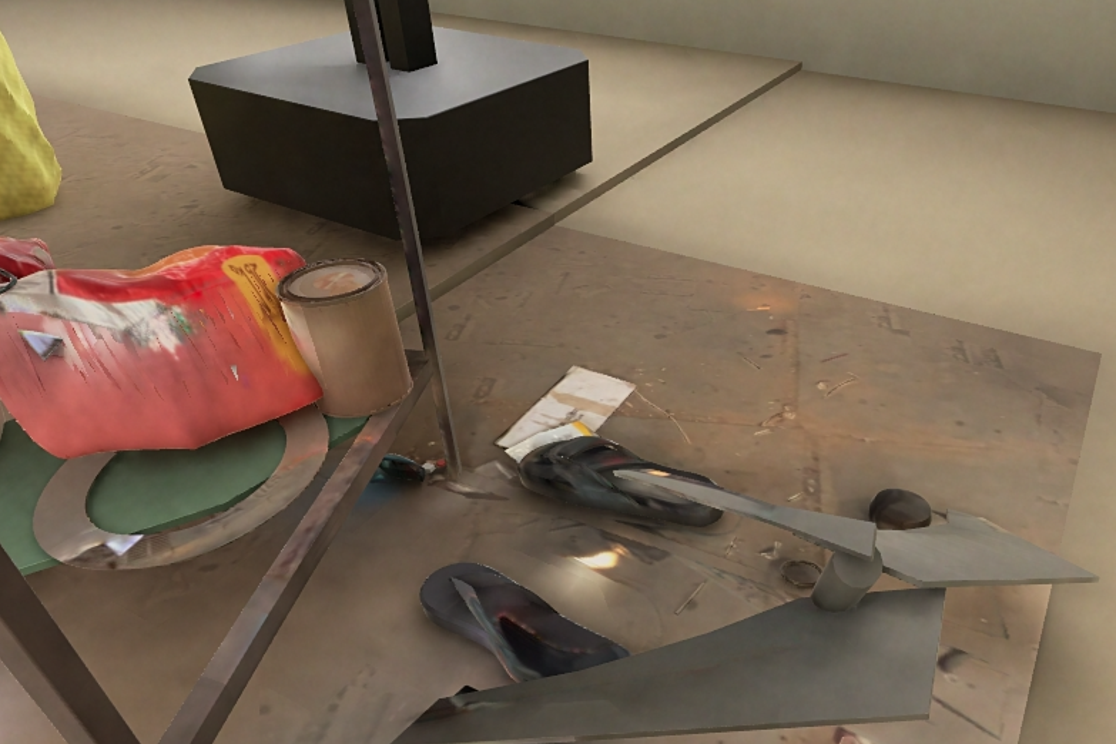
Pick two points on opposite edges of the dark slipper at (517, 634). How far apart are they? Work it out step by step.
Actual span ≈ 8.1 cm
Opposite edges: (501, 662), (540, 598)
Apparent span = √((540 − 501)² + (662 − 598)²) = 75 px
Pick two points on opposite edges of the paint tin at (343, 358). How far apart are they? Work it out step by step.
Actual span ≈ 9.5 cm
Opposite edges: (309, 367), (401, 344)
Apparent span = √((401 − 309)² + (367 − 344)²) = 95 px
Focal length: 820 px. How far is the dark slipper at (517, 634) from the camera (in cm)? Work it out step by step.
Distance from the camera = focal length × actual span / apparent span = 820 × 8.1 / 75 = 88.6 cm
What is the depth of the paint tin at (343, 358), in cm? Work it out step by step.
Distance from the camera = focal length × actual span / apparent span = 820 × 9.5 / 95 = 82.0 cm
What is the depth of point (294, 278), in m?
0.820
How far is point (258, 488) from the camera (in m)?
0.787
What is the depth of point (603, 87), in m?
2.465
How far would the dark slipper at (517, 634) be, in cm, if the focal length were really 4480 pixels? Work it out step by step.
Distance from the camera = focal length × actual span / apparent span = 4480 × 8.1 / 75 = 483.8 cm
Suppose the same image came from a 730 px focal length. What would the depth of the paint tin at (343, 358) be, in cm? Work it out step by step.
Distance from the camera = focal length × actual span / apparent span = 730 × 9.5 / 95 = 73.0 cm
